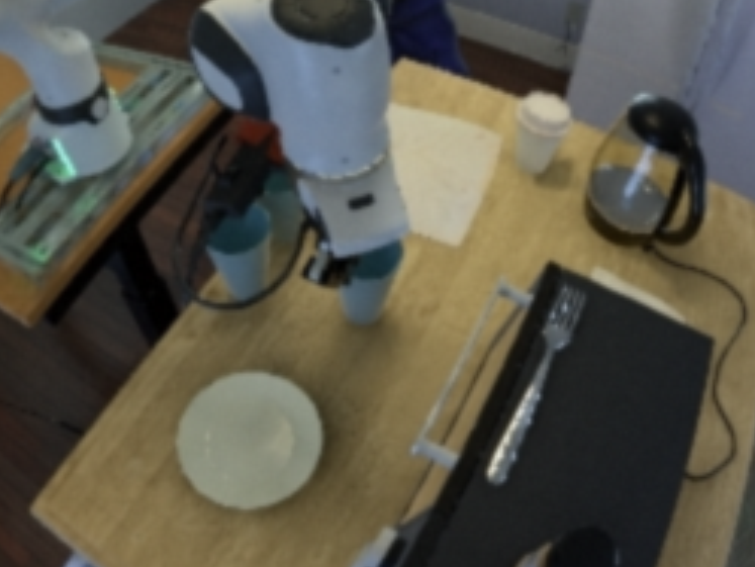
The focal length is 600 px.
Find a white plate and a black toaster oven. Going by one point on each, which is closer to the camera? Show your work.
White plate: at (268, 441), depth ≈ 69.1 cm
Black toaster oven: at (607, 441), depth ≈ 46.9 cm
Depths: 46.9 < 69.1
Closer to the camera: black toaster oven
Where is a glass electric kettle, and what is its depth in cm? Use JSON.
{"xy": [644, 198], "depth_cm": 74.0}
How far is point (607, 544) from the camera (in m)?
0.324
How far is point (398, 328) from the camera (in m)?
0.779
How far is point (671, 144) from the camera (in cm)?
67.9
